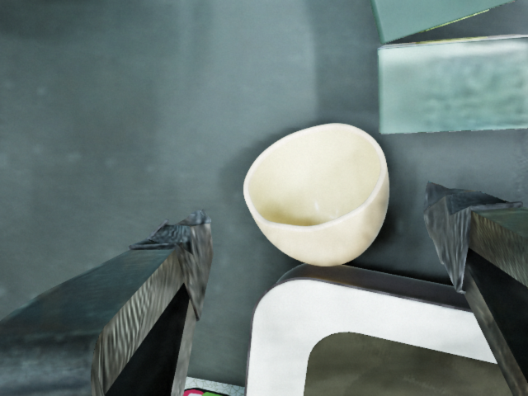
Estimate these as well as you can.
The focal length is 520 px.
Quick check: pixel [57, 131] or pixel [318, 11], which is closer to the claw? pixel [318, 11]
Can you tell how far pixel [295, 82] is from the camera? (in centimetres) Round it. 18 centimeters
